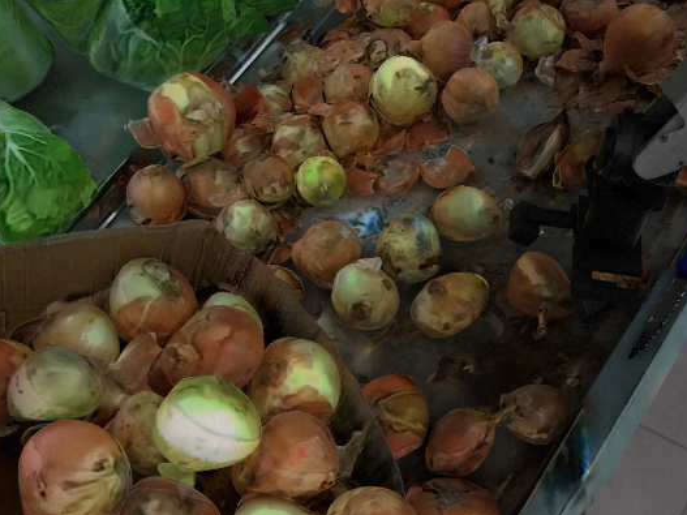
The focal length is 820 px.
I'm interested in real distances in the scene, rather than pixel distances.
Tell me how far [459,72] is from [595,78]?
20.8cm

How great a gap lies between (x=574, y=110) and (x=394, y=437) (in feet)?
1.96

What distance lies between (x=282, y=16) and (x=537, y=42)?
0.43 m

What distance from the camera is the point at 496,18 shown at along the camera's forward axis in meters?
1.31

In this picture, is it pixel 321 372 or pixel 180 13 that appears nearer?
pixel 321 372

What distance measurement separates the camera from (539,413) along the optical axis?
94.3 cm

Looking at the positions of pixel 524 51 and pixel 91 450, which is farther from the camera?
pixel 524 51

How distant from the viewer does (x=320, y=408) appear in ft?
2.61

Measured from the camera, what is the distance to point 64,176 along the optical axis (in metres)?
1.18

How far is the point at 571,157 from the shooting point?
46.95 inches

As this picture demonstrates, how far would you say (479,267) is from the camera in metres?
1.14

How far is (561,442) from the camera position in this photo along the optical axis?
923 mm

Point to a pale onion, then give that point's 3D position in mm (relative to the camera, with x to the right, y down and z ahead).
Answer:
(201,429), at (-118, 143, 674)

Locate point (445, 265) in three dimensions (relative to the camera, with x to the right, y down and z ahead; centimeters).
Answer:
(14.1, 1.1, 115.5)

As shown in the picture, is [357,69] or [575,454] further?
[357,69]

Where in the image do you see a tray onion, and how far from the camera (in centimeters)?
(473, 432), 94.1 centimeters

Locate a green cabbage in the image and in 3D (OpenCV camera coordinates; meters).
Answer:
(31,175), at (-0.442, -0.116, 1.154)

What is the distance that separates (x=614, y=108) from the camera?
1234 millimetres

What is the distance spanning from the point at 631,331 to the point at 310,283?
43.9 centimetres

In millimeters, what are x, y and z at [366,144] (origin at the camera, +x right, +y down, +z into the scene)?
(35, -170, 1246)
